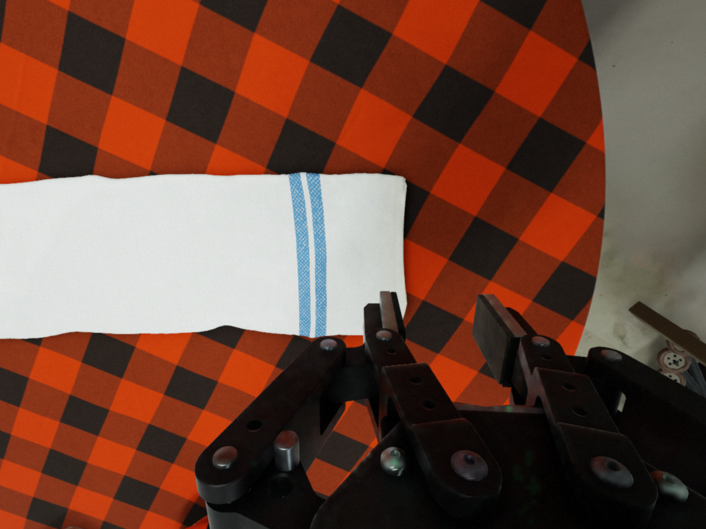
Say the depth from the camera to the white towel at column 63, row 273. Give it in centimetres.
Roughly 30.1 cm.
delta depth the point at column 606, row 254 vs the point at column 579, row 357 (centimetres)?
The point at column 606, row 254 is farther by 94.9 cm.
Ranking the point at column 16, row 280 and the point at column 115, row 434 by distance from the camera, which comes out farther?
The point at column 115, row 434 lies farther out.
